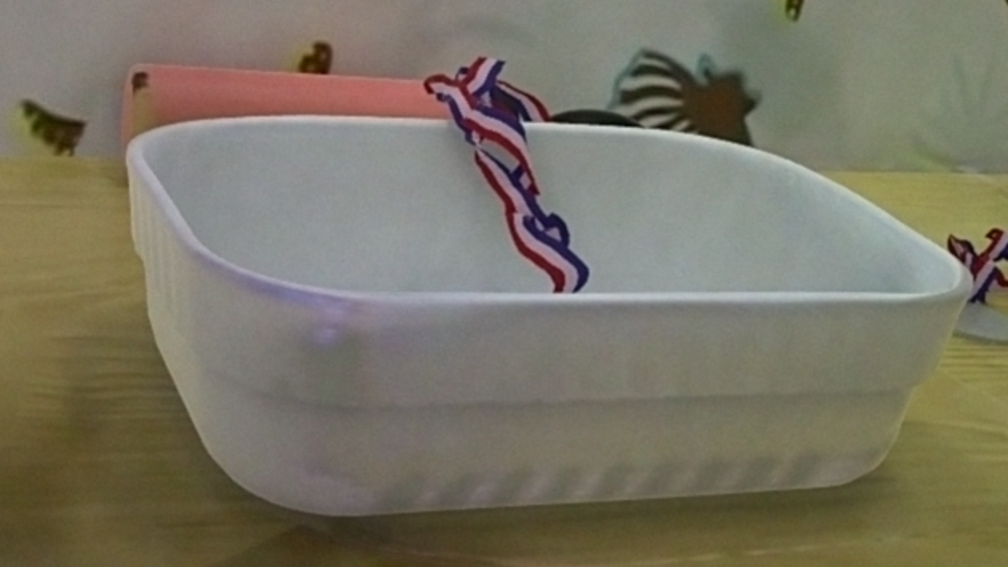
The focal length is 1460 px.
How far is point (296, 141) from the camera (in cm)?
50.8
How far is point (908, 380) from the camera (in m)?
0.43
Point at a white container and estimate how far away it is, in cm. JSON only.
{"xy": [742, 285], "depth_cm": 54.9}
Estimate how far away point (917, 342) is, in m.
0.42
